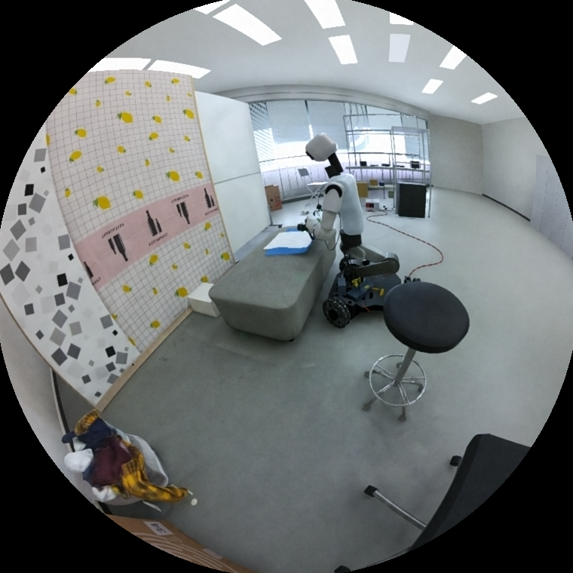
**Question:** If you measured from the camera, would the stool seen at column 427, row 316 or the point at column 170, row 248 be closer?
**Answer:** stool seen at column 427, row 316

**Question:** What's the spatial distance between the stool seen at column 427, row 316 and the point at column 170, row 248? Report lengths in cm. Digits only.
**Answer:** 150.6

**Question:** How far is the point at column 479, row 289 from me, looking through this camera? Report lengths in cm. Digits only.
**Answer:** 111.4

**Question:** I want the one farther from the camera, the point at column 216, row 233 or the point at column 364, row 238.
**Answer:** point at column 364, row 238

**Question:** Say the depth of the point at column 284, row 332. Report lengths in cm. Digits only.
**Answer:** 102.7

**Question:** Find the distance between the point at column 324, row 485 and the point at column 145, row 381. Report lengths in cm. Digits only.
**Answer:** 115.4

